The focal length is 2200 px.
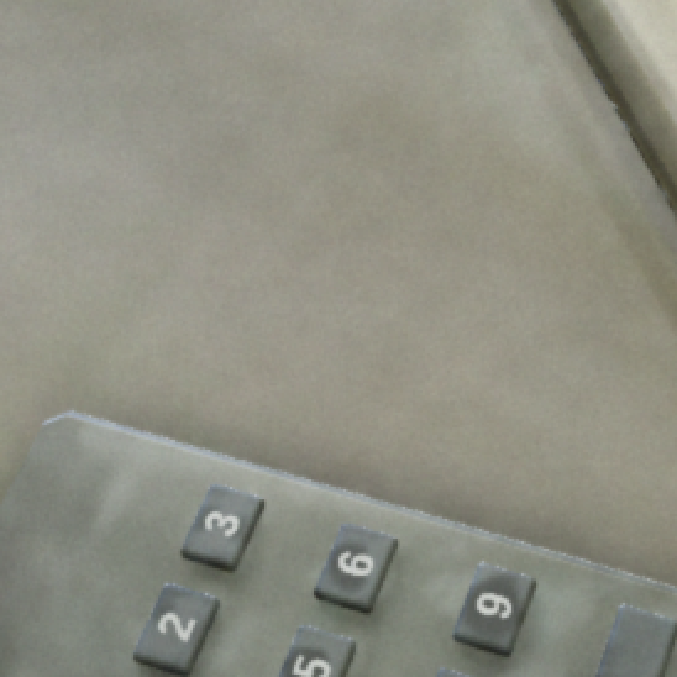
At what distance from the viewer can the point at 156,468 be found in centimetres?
24.1

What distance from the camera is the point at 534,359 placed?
259 millimetres

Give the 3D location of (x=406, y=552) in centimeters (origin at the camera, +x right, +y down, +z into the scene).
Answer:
(0.7, 2.2, 23.3)

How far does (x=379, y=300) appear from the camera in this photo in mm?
262

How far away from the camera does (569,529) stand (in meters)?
0.247

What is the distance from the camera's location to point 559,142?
27.7 cm

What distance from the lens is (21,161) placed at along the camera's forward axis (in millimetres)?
269

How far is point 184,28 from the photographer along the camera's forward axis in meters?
0.283

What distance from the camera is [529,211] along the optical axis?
0.270 metres

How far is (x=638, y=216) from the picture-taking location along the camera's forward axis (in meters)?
0.273
